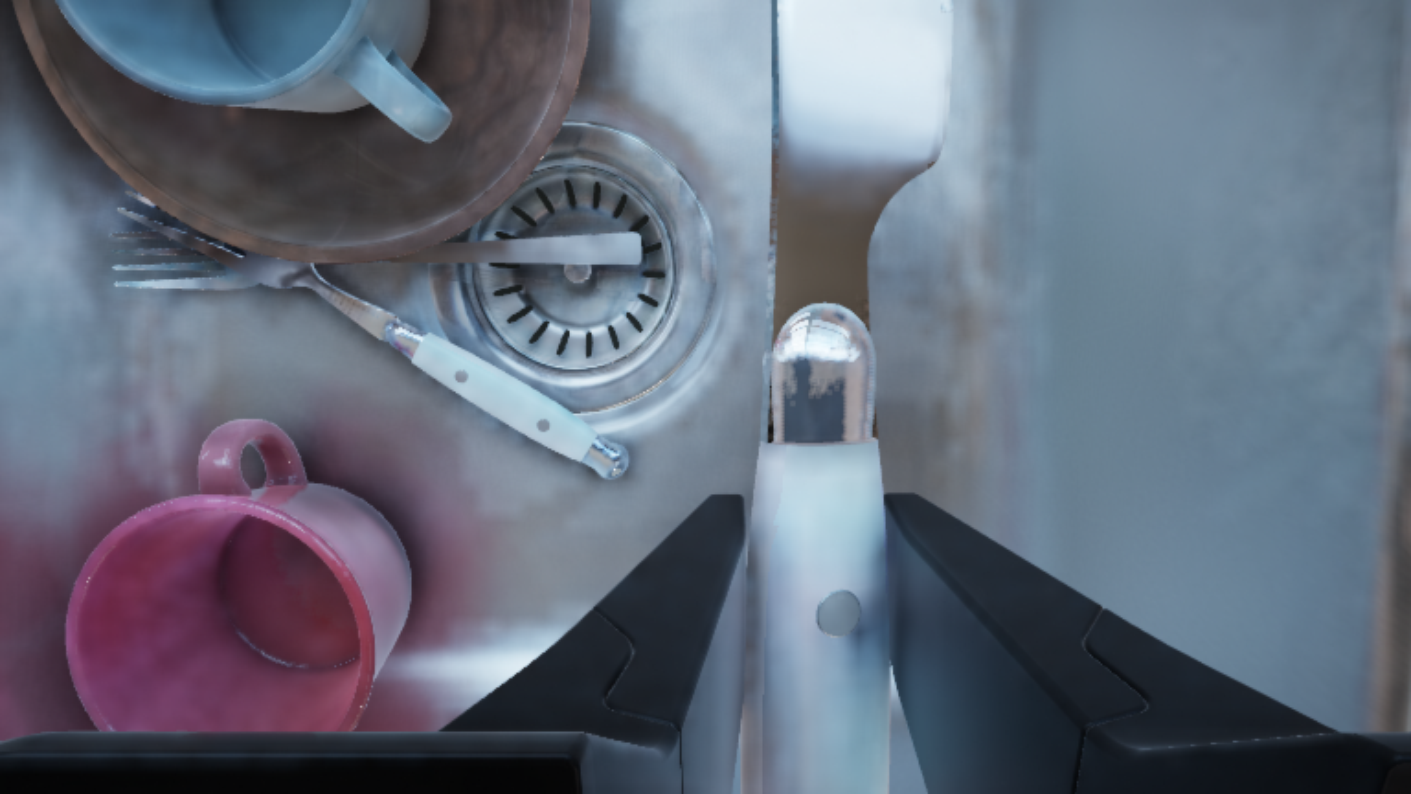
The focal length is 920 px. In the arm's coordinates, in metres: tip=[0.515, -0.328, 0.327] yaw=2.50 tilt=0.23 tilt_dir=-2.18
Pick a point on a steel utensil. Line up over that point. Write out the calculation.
Steel utensil: pixel (530, 252)
Going straight down, the gripper lands at: (756, 342)
Offset right in the picture ~ -0.089 m
Offset up in the picture ~ 0.035 m
Picture right, in the arm's axes = (cos(yaw), sin(yaw)) = (cos(2.50), sin(2.50)) = (-0.801, 0.598)
Picture up, in the arm's axes = (-sin(yaw), cos(yaw)) = (-0.598, -0.801)
Move = offset right * picture right + offset up * picture up = -0.089 * (-0.801, 0.598) + 0.035 * (-0.598, -0.801) = (0.050, -0.081) m
Target = tip + move = (0.515, -0.328) + (0.050, -0.081) = (0.565, -0.409) m
Length of the move = sqrt(0.050**2 + (-0.081)**2) = 0.095 m
Already lined up (within 0.02 m)? 0.095 >= 0.02, so no
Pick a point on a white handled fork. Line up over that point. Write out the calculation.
White handled fork: pixel (456, 361)
Going straight down, the gripper lands at: (756, 342)
Offset right in the picture ~ -0.111 m
Offset up in the picture ~ -0.005 m
Picture right, in the arm's axes = (cos(yaw), sin(yaw)) = (cos(2.50), sin(2.50)) = (-0.801, 0.598)
Picture up, in the arm's axes = (-sin(yaw), cos(yaw)) = (-0.598, -0.801)
Move = offset right * picture right + offset up * picture up = -0.111 * (-0.801, 0.598) + (-0.005) * (-0.598, -0.801) = (0.092, -0.062) m
Target = tip + move = (0.515, -0.328) + (0.092, -0.062) = (0.607, -0.390) m
Length of the move = sqrt(0.092**2 + (-0.062)**2) = 0.111 m
Already lined up (within 0.02 m)? 0.111 >= 0.02, so no
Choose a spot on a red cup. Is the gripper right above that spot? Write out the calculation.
Red cup: pixel (204, 644)
Going straight down, the gripper lands at: (756, 342)
Offset right in the picture ~ -0.209 m
Offset up in the picture ~ -0.109 m
Picture right, in the arm's axes = (cos(yaw), sin(yaw)) = (cos(2.50), sin(2.50)) = (-0.801, 0.598)
Picture up, in the arm's axes = (-sin(yaw), cos(yaw)) = (-0.598, -0.801)
Move = offset right * picture right + offset up * picture up = -0.209 * (-0.801, 0.598) + (-0.109) * (-0.598, -0.801) = (0.233, -0.038) m
Target = tip + move = (0.515, -0.328) + (0.233, -0.038) = (0.748, -0.366) m
Length of the move = sqrt(0.233**2 + (-0.038)**2) = 0.236 m
Lined up (within 0.02 m)? 0.236 >= 0.02, so no
